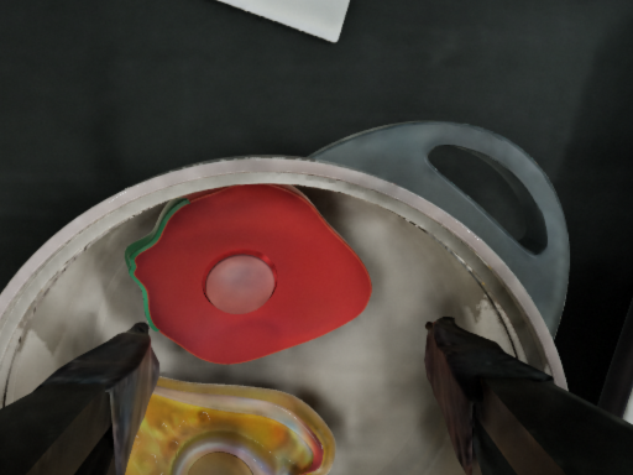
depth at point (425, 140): 13 centimetres
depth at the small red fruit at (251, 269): 15 centimetres
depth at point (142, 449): 17 centimetres
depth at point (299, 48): 17 centimetres
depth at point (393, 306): 18 centimetres
